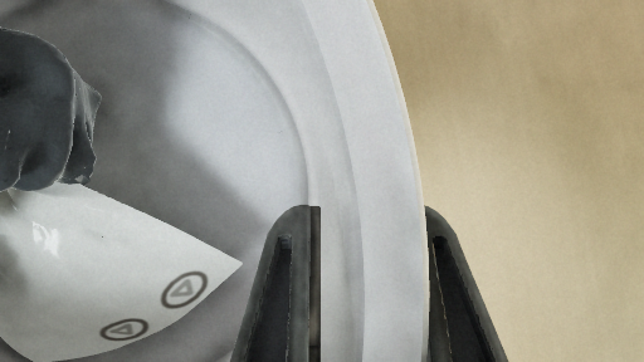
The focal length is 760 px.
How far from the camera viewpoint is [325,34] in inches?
4.14

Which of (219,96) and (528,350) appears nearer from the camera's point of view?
(219,96)

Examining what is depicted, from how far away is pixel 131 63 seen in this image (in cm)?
34.3

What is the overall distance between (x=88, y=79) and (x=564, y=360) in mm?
288

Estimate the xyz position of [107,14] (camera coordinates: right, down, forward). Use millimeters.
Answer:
(-96, -75, 343)

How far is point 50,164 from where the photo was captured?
24.7cm

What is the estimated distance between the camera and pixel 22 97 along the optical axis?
0.23 metres

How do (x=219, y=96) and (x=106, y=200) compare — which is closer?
(x=106, y=200)

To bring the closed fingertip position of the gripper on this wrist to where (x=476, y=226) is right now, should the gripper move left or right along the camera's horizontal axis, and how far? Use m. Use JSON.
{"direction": "right", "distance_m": 0.078}

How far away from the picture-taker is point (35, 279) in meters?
0.29

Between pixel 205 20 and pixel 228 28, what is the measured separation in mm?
21

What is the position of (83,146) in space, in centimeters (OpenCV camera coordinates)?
(-8.5, -1.2, 27.3)

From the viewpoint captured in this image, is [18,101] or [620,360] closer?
[18,101]

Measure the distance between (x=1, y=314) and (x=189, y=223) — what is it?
0.09m

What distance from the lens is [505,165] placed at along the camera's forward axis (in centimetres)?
41.5

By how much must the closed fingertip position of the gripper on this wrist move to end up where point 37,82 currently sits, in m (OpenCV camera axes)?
(-0.096, -0.038, 0.101)

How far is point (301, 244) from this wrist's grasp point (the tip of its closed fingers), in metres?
0.02

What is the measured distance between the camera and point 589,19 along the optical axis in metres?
0.41

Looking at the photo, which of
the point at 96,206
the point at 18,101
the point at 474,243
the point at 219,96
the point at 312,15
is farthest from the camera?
the point at 474,243

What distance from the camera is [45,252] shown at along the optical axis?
285 mm

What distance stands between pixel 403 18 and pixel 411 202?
0.32m

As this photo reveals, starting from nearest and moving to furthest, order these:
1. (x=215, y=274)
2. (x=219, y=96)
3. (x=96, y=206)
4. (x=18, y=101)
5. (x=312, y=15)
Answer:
(x=312, y=15), (x=18, y=101), (x=96, y=206), (x=215, y=274), (x=219, y=96)

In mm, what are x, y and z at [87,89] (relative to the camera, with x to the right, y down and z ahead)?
(-95, -37, 308)

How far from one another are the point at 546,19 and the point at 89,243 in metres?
0.27

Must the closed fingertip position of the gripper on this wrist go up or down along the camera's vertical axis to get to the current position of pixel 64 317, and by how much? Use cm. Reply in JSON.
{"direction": "down", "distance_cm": 4.7}

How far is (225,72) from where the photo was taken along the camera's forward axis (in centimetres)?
34.3

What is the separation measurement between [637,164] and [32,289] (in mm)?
312
